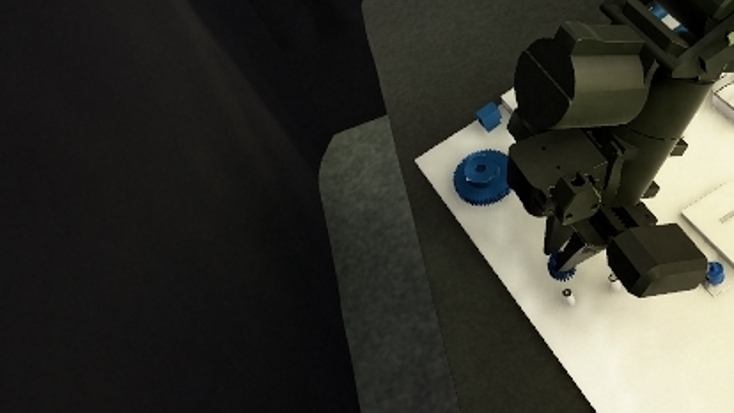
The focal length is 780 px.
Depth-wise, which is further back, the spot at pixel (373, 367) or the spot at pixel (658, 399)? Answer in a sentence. Of the two, the spot at pixel (373, 367) and the spot at pixel (658, 399), the farther is the spot at pixel (373, 367).
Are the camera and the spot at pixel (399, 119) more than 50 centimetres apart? yes
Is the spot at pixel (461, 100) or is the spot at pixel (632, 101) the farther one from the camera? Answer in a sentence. In terms of distance to the camera, between the spot at pixel (461, 100) and the spot at pixel (632, 101) the larger belongs to the spot at pixel (461, 100).
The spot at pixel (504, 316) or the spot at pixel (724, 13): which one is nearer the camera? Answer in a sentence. Comparing the spot at pixel (504, 316) and the spot at pixel (724, 13), the smaller distance from the camera belongs to the spot at pixel (724, 13).
